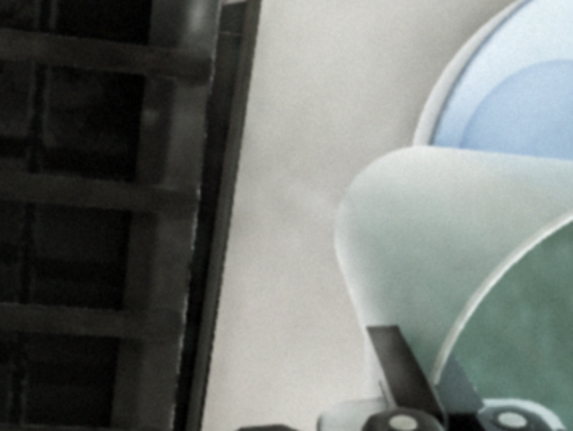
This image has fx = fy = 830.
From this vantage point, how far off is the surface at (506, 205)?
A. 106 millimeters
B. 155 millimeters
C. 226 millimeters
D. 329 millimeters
B.
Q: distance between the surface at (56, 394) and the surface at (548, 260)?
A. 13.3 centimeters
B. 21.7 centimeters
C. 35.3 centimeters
B.
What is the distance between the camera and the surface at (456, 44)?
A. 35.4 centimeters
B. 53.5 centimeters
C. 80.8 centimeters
A.
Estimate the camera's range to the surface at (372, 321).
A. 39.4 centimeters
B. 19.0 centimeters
B.
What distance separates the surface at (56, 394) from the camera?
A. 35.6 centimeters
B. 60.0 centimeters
A.
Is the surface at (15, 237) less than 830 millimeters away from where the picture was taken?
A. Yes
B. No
A.
